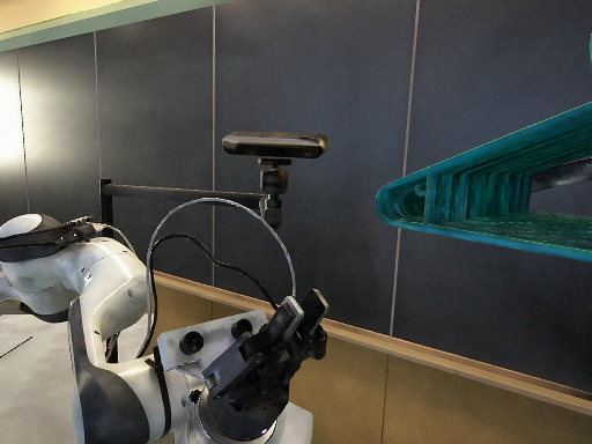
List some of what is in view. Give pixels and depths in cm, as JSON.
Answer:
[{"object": "green hanger", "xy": [584, 108], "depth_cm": 28.9}]

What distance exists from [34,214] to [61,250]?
0.267 ft

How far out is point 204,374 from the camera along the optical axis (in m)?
0.342

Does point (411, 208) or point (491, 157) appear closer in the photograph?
point (491, 157)

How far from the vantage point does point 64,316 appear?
741 mm

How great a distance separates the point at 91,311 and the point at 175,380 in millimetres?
180

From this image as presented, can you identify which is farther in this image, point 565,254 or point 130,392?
point 130,392

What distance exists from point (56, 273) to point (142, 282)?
0.557ft

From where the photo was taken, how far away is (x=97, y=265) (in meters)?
0.650

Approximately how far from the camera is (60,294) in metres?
0.714

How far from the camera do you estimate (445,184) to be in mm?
406

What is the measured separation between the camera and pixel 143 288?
2.126ft

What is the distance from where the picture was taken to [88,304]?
0.575m

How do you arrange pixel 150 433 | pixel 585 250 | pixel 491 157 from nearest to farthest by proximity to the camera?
pixel 585 250 < pixel 491 157 < pixel 150 433

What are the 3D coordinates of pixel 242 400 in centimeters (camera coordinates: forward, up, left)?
(37.5, -16.6, 5.0)

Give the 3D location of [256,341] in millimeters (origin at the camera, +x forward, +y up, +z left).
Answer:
(331, -98, 33)

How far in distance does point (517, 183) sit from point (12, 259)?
0.764 m

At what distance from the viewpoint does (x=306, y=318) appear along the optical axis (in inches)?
13.67
